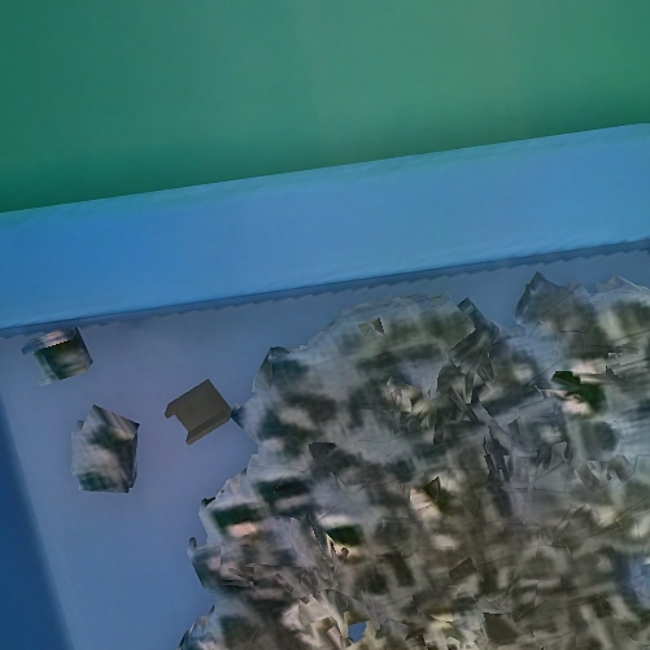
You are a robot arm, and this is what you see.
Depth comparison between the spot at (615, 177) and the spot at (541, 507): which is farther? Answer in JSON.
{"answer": "spot at (541, 507)"}

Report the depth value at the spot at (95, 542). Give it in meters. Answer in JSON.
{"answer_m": 0.130}

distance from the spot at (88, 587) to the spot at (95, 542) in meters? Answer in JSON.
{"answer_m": 0.008}

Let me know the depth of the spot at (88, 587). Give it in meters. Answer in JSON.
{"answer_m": 0.133}

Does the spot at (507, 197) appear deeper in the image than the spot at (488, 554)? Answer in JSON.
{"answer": false}

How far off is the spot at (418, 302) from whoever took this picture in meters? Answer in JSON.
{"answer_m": 0.114}

